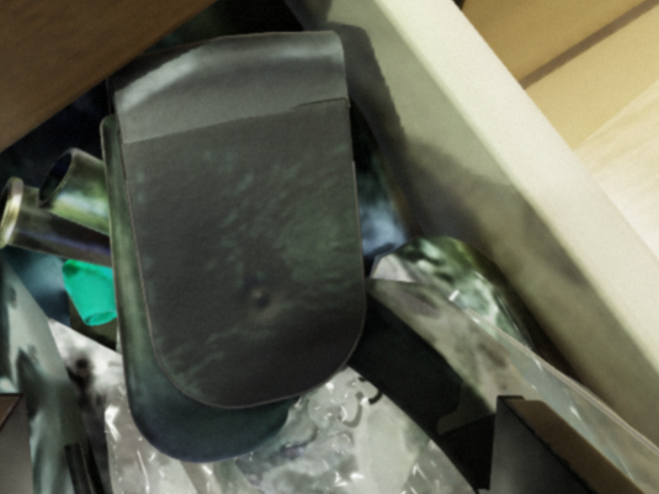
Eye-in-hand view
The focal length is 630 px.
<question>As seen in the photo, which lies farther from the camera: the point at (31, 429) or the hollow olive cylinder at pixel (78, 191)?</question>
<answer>the point at (31, 429)</answer>
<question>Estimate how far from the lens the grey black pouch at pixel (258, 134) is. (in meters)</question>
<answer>0.131m</answer>
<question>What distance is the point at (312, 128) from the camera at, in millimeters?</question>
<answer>136mm</answer>
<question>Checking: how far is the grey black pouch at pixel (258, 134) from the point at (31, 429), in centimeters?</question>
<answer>9.4cm</answer>
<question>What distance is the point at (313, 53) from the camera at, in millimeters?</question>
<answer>134mm</answer>
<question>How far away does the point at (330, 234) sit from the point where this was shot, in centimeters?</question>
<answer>14.1cm</answer>
